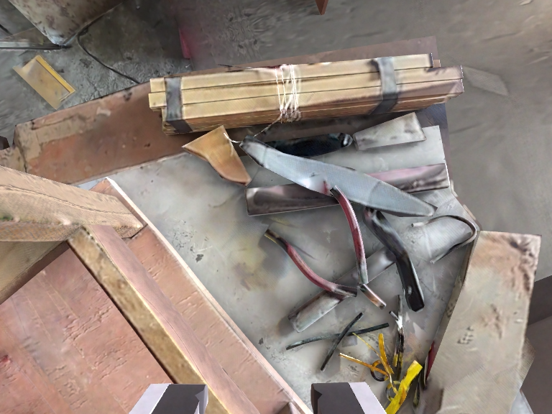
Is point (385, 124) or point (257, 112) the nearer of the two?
point (257, 112)

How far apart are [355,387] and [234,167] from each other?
282 millimetres

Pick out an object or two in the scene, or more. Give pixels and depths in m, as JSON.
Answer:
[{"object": "wooden board", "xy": [477, 374], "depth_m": 0.331}, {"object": "dark brownish-purple bar", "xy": [298, 198], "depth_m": 0.329}, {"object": "yellow curled strip", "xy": [399, 394], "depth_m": 0.331}, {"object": "grey-blue blade", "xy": [357, 182], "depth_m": 0.330}]

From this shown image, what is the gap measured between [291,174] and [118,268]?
0.633ft

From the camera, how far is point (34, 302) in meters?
0.313

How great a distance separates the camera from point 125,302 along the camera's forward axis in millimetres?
206

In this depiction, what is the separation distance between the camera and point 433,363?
330 mm

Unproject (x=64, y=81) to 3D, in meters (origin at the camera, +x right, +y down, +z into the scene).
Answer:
(-0.870, -0.515, 1.208)

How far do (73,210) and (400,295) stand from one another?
1.101 feet

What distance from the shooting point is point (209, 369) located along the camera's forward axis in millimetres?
222

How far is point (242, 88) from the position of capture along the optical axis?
0.313 metres

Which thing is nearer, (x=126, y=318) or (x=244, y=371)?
(x=126, y=318)

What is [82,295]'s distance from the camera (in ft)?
1.035

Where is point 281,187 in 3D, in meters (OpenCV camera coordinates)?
(0.006, -0.021, 0.329)

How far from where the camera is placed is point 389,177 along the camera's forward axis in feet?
1.102

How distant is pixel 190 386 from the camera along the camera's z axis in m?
0.075

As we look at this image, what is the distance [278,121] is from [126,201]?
0.194 m
